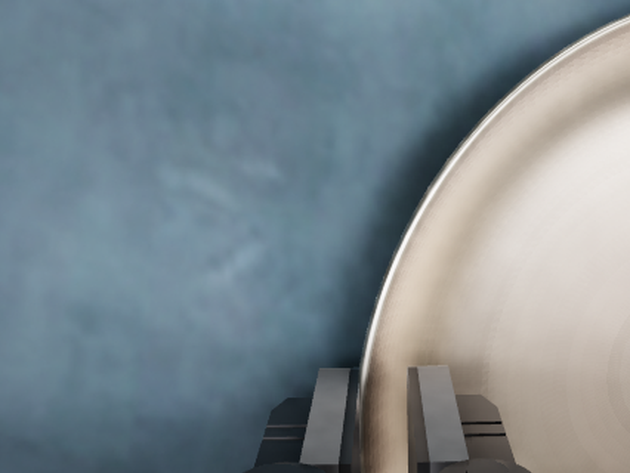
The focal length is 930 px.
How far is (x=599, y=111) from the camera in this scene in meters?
0.160

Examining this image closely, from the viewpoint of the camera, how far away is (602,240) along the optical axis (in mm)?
166

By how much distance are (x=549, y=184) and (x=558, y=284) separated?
0.019 meters

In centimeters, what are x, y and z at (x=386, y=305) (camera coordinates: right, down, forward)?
(1.1, 1.1, 14.5)

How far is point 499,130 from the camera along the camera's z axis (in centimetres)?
14.8

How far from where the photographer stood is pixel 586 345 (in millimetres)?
170

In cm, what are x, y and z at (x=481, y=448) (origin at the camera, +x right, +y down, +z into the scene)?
(2.3, 3.0, 13.1)

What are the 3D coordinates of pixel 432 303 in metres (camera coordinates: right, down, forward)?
(0.020, 0.011, 0.159)

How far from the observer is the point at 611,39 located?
14.7cm

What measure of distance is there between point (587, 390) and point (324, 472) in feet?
0.246

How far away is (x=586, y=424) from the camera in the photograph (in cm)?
17.4

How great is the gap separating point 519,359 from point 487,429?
0.108 ft

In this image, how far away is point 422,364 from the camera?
161 mm

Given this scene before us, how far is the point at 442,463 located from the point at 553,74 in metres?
0.064

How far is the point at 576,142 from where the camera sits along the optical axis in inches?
6.32

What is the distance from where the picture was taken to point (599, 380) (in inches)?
6.78
